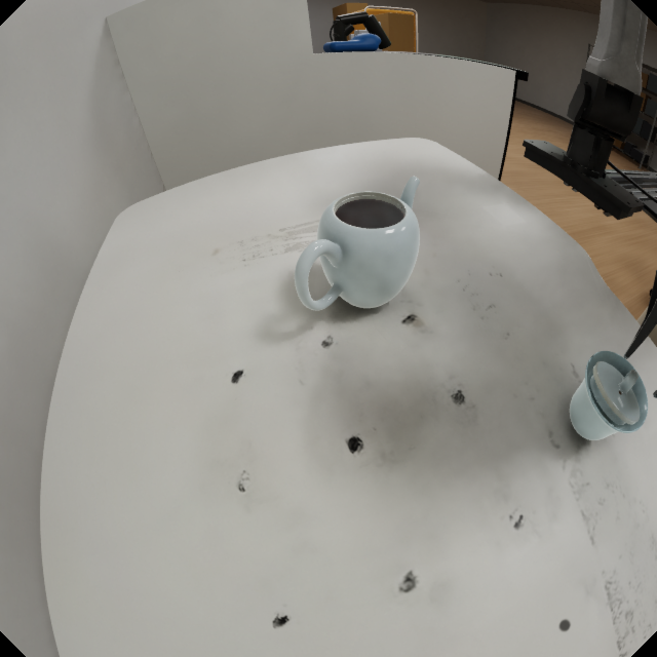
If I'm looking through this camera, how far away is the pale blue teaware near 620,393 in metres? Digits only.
0.115

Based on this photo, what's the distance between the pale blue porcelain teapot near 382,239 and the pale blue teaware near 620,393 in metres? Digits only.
0.169

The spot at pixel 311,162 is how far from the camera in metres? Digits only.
0.434

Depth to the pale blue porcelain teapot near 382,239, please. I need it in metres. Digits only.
0.171

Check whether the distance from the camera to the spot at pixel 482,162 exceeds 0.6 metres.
Yep.

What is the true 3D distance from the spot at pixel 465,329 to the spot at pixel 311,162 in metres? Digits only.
0.364

